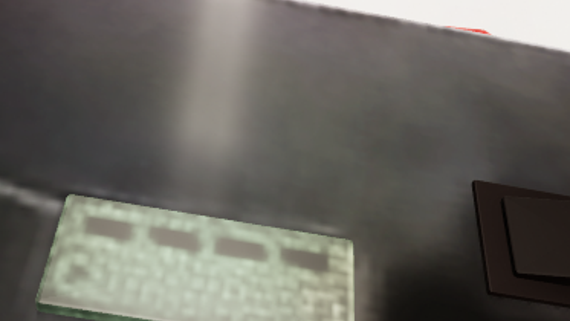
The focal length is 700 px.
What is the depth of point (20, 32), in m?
0.135
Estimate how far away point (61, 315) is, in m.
0.102
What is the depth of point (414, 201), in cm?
12.5
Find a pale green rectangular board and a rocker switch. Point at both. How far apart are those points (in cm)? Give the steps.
Pale green rectangular board: pixel (251, 288), depth ~ 10.6 cm
Rocker switch: pixel (561, 249), depth ~ 11.8 cm
Gap in the image plane ~ 5.3 cm
Depth gap = 11.8 - 10.6 = 1.2 cm
Distance = sqrt(gap in the image plane**2 + depth gap**2) = sqrt(5.3**2 + 1.2**2) = 5.4 cm
